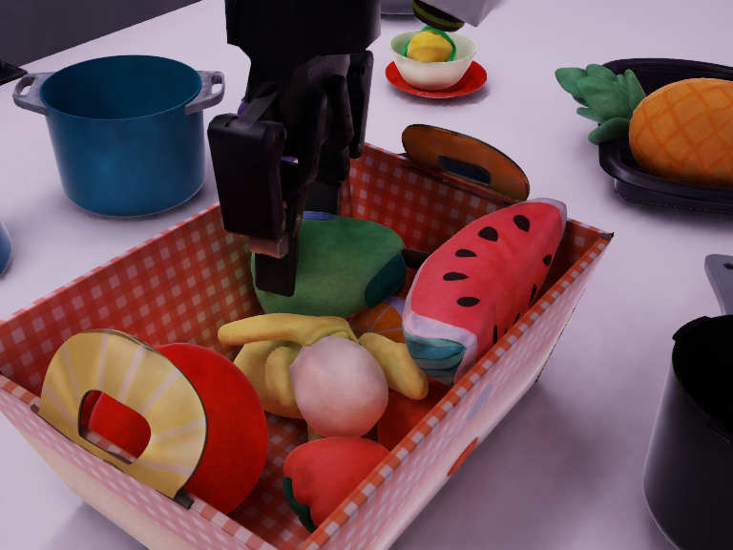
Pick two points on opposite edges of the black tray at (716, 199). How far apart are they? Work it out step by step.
True size ~ 10.1 cm
Edges: (598, 157), (722, 213)
Apparent size = sqrt((722 - 598)**2 + (213 - 157)**2) = 136 px
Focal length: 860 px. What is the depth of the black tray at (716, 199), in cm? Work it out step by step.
Depth = focal length * true size / apparent size = 860 * 10.1 / 136 = 63.9 cm
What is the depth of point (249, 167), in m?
0.37
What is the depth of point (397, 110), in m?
0.78
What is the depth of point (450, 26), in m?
0.34
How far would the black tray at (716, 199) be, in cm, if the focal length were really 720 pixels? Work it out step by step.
Depth = focal length * true size / apparent size = 720 * 10.1 / 136 = 53.5 cm
